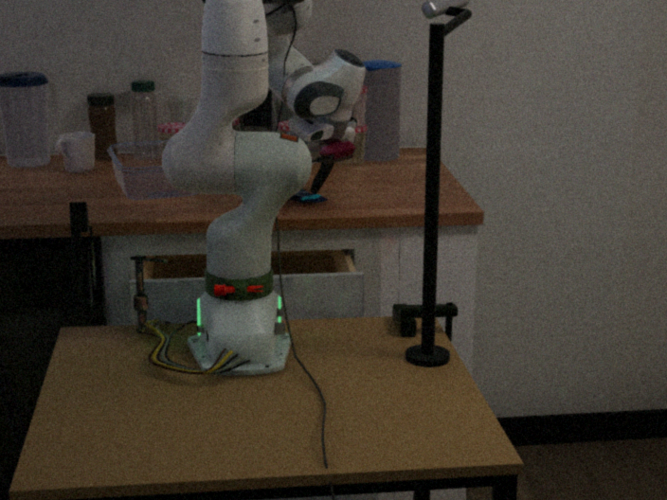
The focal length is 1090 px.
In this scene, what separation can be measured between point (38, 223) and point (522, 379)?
156.0 cm

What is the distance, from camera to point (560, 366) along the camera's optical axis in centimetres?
319.5

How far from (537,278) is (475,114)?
52.1cm

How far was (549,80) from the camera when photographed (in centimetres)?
292.7

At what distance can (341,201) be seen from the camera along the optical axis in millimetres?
2421

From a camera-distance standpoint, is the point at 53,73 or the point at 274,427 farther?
the point at 53,73

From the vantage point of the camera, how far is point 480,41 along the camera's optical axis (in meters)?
2.88

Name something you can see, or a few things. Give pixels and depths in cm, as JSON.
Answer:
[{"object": "white mug", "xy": [72, 146], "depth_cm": 263.3}, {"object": "pitcher", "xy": [17, 102], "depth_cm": 265.5}]

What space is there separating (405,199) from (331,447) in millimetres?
943

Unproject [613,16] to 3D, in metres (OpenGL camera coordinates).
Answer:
(0.746, 0.622, -2.890)

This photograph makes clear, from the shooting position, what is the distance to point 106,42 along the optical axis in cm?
278.7

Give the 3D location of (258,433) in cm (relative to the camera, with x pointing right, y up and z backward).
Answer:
(-11.4, -27.8, -164.4)

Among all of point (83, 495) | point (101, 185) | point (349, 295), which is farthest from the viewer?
point (101, 185)

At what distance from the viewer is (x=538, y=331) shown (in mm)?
3153

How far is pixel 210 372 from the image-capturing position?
179.5 cm

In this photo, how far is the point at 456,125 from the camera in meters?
2.94

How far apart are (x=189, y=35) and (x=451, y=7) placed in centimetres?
106.6

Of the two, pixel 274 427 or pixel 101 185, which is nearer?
pixel 274 427
